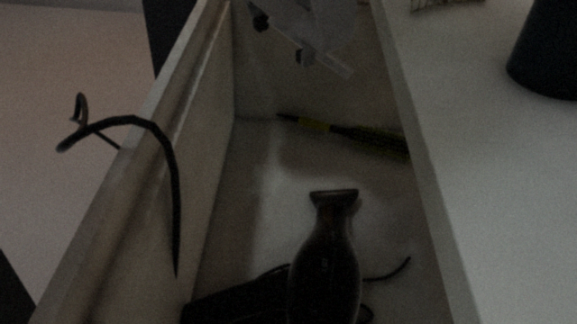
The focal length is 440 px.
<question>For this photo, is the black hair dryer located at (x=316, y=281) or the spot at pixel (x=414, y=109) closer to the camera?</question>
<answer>the spot at pixel (x=414, y=109)</answer>
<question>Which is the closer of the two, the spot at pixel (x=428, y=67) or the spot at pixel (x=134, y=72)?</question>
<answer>the spot at pixel (x=428, y=67)</answer>
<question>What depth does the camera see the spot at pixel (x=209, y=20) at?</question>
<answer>0.584 metres</answer>
